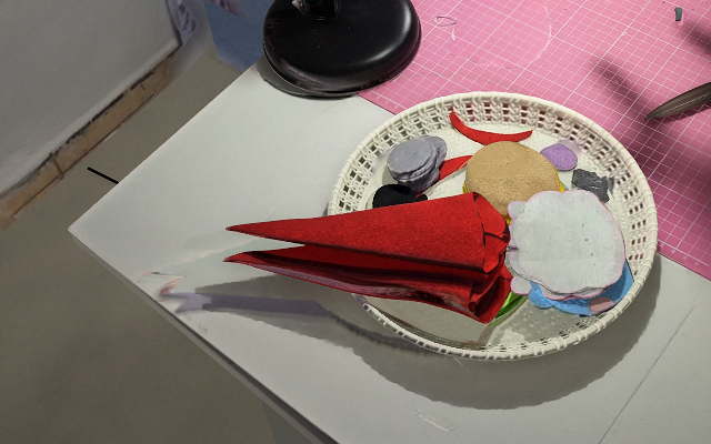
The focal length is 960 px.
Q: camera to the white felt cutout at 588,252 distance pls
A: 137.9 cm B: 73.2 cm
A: B: 73.2 cm
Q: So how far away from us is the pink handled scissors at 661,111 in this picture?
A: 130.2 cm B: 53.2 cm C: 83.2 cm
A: C: 83.2 cm
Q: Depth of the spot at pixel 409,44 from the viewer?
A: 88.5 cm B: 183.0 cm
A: A: 88.5 cm
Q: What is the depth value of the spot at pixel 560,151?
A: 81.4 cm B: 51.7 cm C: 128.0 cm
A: A: 81.4 cm
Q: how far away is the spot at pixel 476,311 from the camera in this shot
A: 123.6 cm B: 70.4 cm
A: B: 70.4 cm
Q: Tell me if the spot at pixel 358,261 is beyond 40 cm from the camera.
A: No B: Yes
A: B: Yes
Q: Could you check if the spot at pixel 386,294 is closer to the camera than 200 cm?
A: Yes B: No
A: A: Yes
